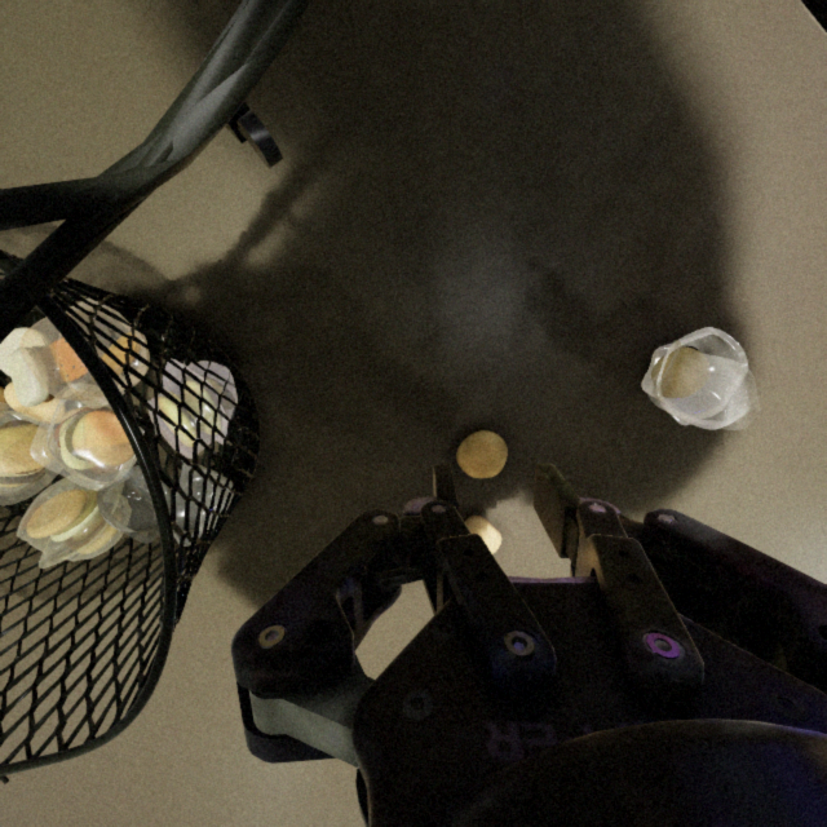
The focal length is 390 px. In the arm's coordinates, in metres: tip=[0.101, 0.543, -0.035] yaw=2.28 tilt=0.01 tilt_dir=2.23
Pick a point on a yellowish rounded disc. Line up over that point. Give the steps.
Yellowish rounded disc: pixel (480, 460)
Where the gripper would land: (484, 468)
Error right in the image ≈ -0.002 m
Error up in the image ≈ 0.003 m
Image right, in the arm's axes = (cos(yaw), sin(yaw)) = (cos(2.28), sin(2.28)) = (-0.651, 0.759)
Image up, in the arm's axes = (-sin(yaw), cos(yaw)) = (-0.759, -0.651)
Move = error right × image right + error up × image up = -0.002 × (-0.651, 0.759) + 0.003 × (-0.759, -0.651) = (-0.001, -0.003) m
Target = tip + move = (0.101, 0.543) + (-0.001, -0.003) = (0.100, 0.540) m
Distance to move = √((-0.001)² + (-0.003)²) = 0.003 m
Already lined up (within 0.02 m)? 0.003 < 0.02, so yes
